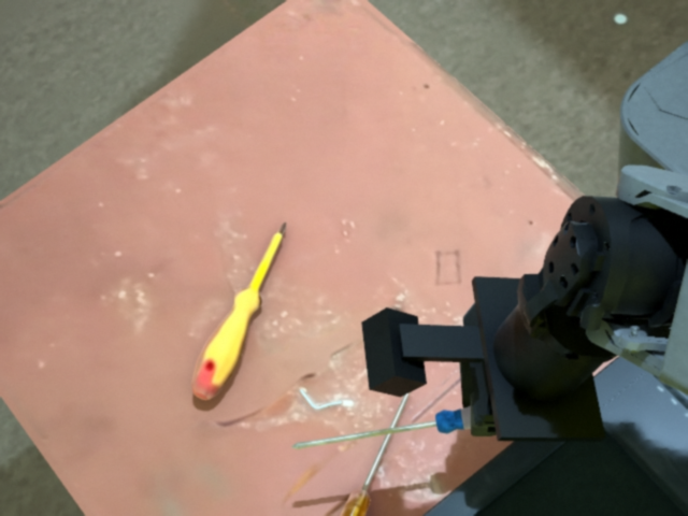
(1) How far is pixel column 586, row 391 from me, looking through this camera, in cm? Just the number.
Solution: 78.4
(2) Roughly how much farther back than pixel column 514, row 398 is the yellow screwdriver at column 205, row 383, in cm? Just the number.
Solution: 19.6
(3) In this picture, how far from the camera is the long screwdriver at column 359, row 507, in cm? Just the number.
Solution: 91.6
(4) Compare the depth of pixel column 604, row 479 and pixel column 644, row 79; which is closer to the camera?
Solution: pixel column 604, row 479
